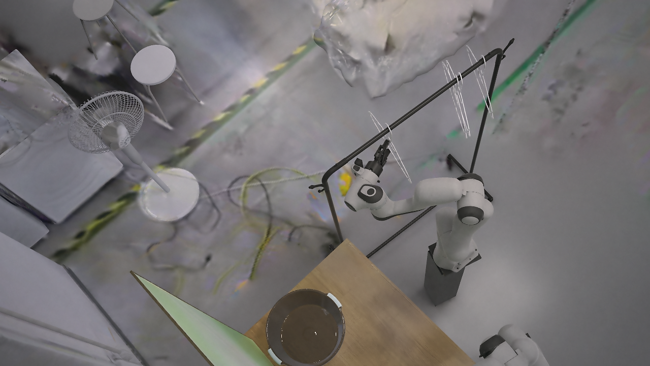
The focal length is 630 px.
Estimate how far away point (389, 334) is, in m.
3.032
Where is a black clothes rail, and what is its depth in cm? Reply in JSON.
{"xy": [336, 166], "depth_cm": 258.2}
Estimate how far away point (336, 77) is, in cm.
447.2
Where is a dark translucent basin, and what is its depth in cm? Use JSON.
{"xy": [296, 342], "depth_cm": 306.2}
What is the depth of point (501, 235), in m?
3.891
